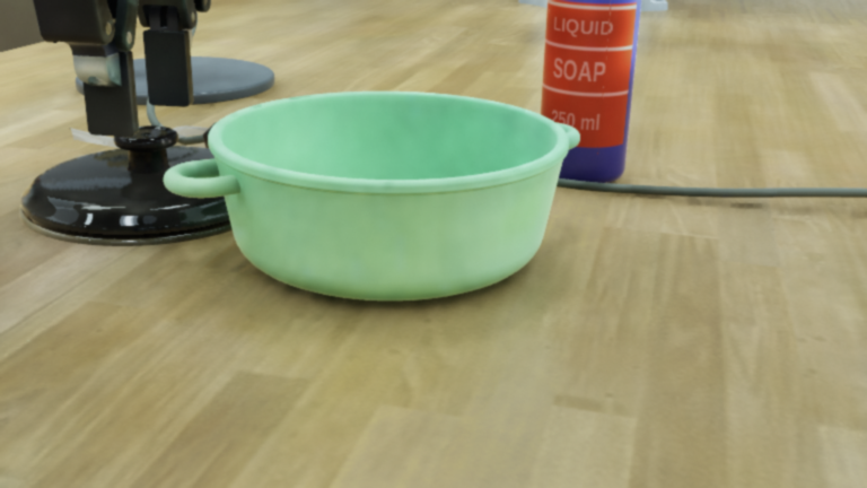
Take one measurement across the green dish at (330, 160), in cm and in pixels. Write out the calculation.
Real span ≈ 14.7 cm
Edge pixels: (182, 195), (554, 195)
Span in the image = 554 − 182 = 372 px
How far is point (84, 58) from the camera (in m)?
0.41
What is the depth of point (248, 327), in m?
0.36
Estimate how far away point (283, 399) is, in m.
0.31
